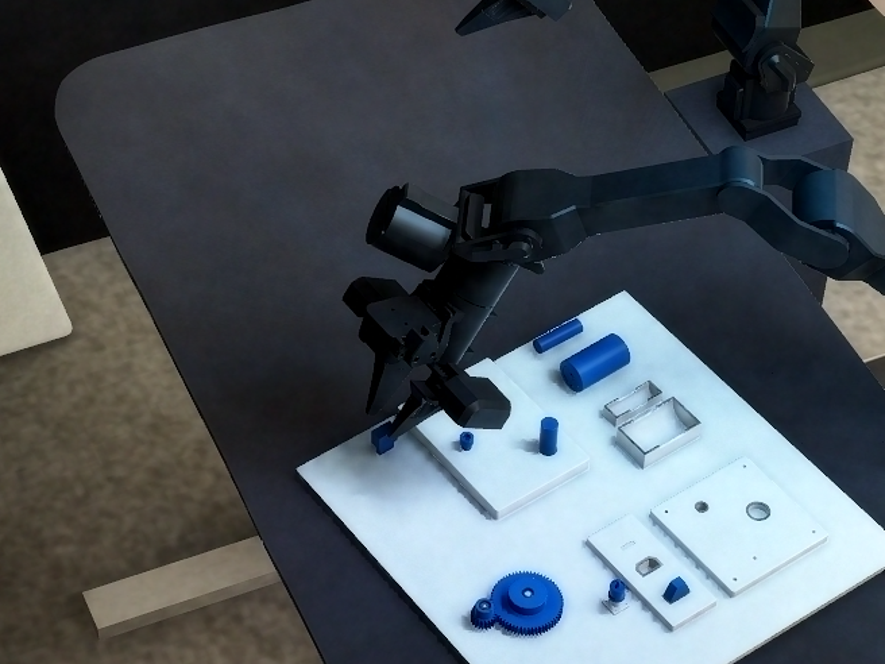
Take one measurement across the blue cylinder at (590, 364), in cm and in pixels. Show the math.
Physical size ≈ 6.5 cm
Endpoints: (563, 380), (625, 345)
Size in pixels = √((625 - 563)² + (380 - 345)²) = 71 px
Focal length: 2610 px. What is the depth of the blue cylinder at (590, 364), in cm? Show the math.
Distance from the camera = focal length · physical size / size in pixels = 2610 · 6.5 / 71 = 238.9 cm
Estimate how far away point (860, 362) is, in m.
2.438
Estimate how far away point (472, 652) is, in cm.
222.1
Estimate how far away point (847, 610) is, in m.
2.243
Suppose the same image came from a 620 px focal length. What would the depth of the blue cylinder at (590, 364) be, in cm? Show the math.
Distance from the camera = focal length · physical size / size in pixels = 620 · 6.5 / 71 = 56.8 cm
